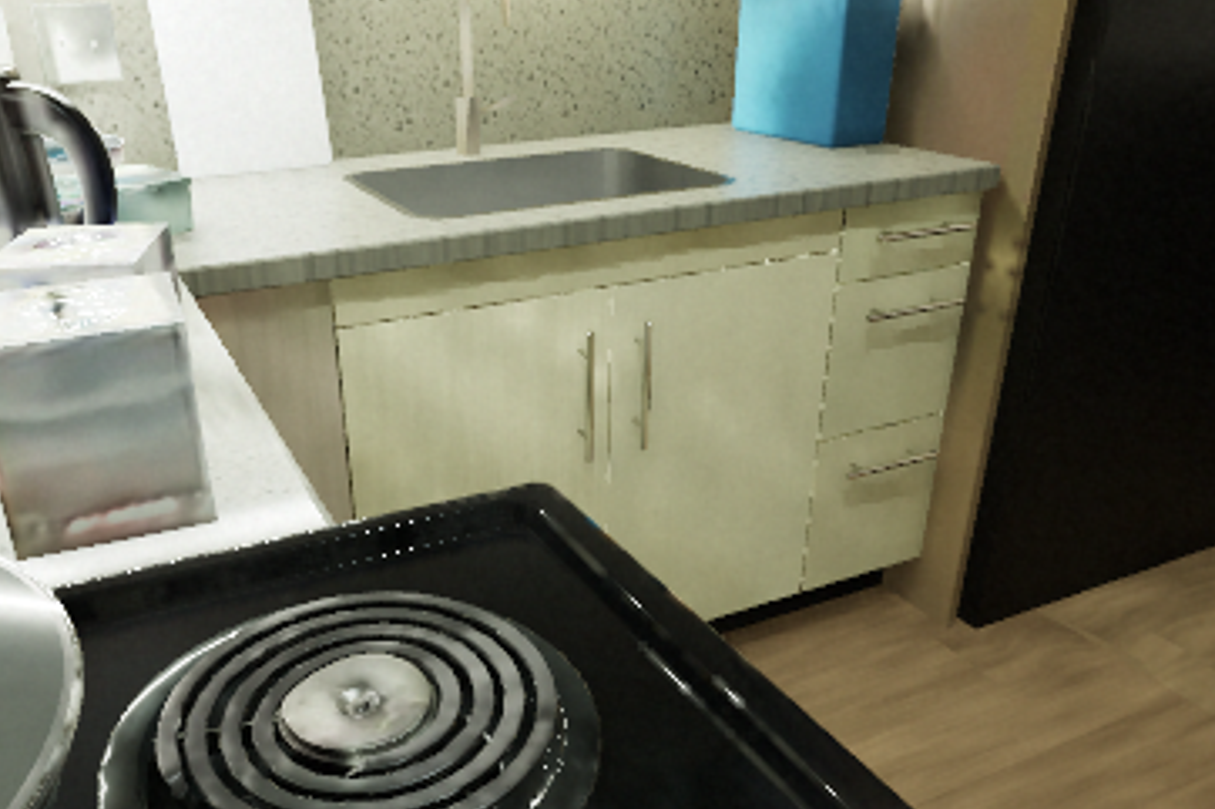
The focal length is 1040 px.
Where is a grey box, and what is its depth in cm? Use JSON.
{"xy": [78, 407], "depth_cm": 58.8}
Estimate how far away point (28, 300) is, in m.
0.64
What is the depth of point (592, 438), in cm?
153.2
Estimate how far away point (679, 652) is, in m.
0.42
